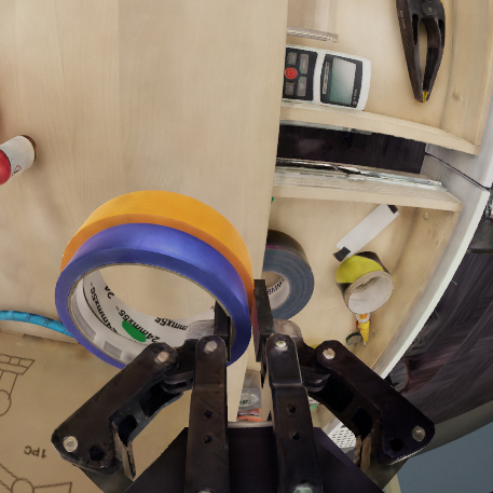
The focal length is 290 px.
Give me the fingertip distance to the small bottle @ column 0, row 160. (Unit: inches) No need to be exact. Answer: About 7in.
how much further forward from fingertips to the black yellow spring clamp @ column 428, row 3
(Unit: inches) No need to be exact. Answer: Approx. 8in.
How far does the hand have to reach forward to get level with the yellow black tape roll @ column 357, row 266 (inches)? No need to be exact. Answer: Roughly 8in ahead of the tips.
Relative to the gripper, is the black yellow spring clamp @ column 428, row 3 on the left? Answer: No.
